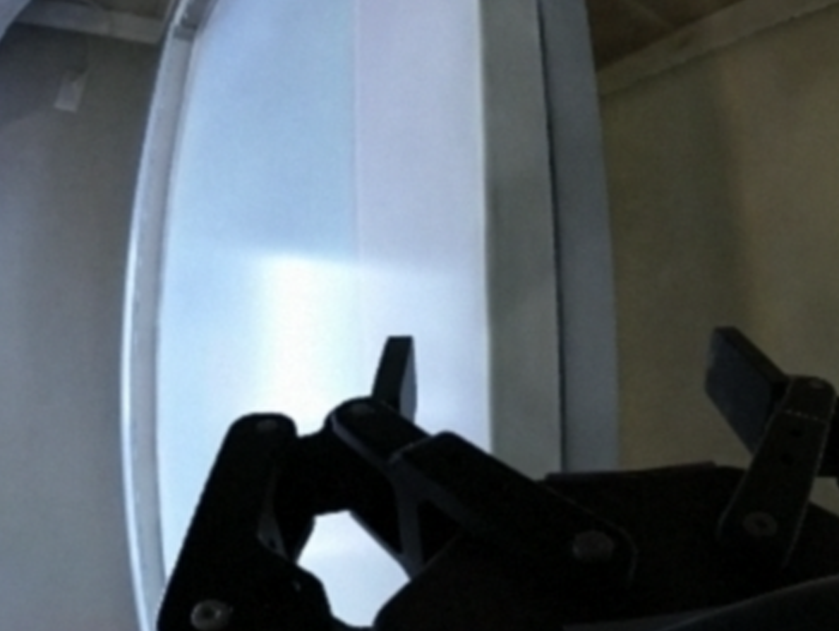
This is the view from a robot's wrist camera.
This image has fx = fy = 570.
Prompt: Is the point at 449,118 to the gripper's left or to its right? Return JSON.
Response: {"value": "left"}

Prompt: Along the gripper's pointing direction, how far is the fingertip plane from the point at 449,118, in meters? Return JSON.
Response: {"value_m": 0.075}

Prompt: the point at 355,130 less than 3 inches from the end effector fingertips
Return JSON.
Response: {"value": false}

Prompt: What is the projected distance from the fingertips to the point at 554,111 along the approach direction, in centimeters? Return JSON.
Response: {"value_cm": 9.2}

